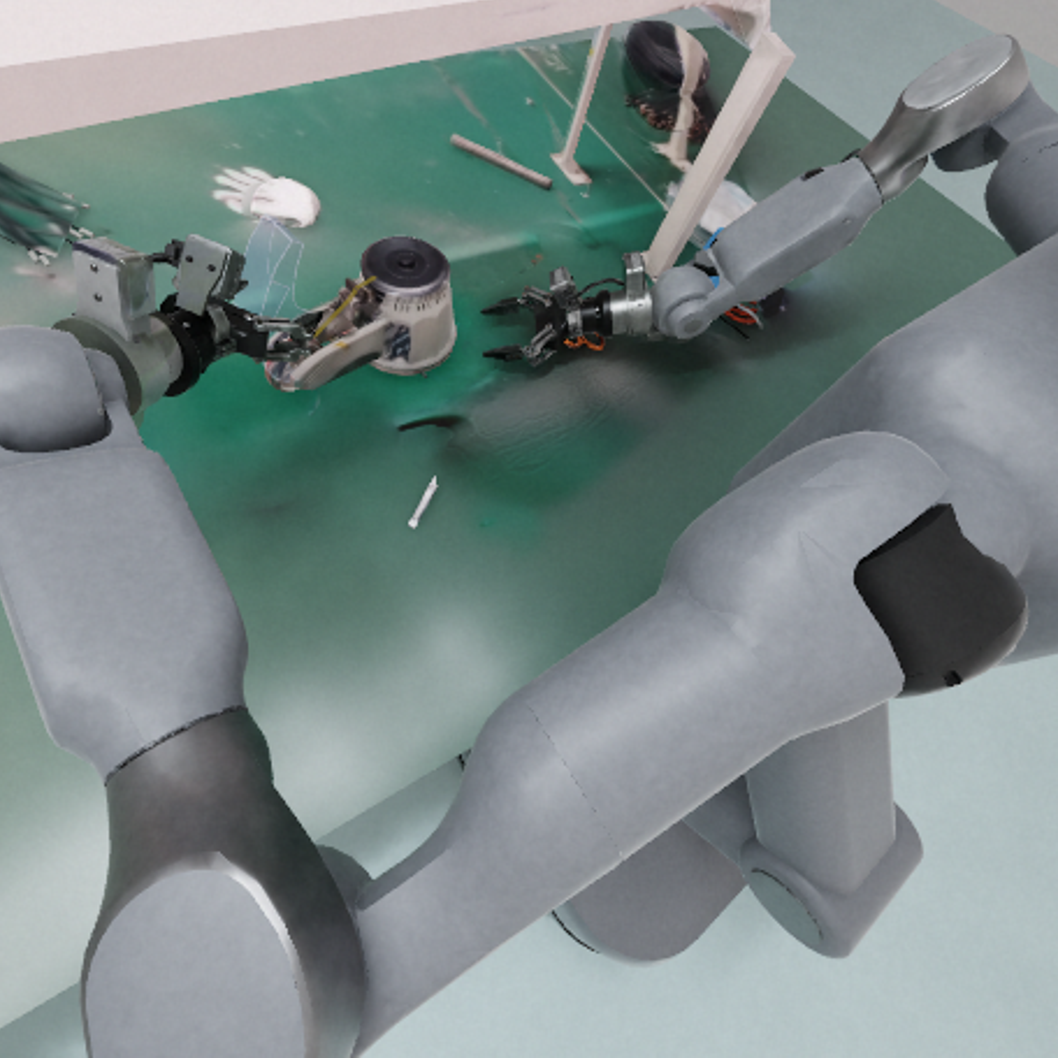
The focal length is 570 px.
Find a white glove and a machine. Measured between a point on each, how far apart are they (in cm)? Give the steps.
White glove: at (300, 212), depth ≈ 96.2 cm
Machine: at (388, 330), depth ≈ 78.1 cm
Gap in the image plane ≈ 30.9 cm
Depth gap = 96.2 - 78.1 = 18.1 cm
Straight-line distance = √(gap in the image plane² + depth gap²) = √(30.9² + 18.1²) = 35.8 cm
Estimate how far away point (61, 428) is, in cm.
34.8
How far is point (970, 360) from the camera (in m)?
0.293
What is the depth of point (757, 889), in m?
0.792
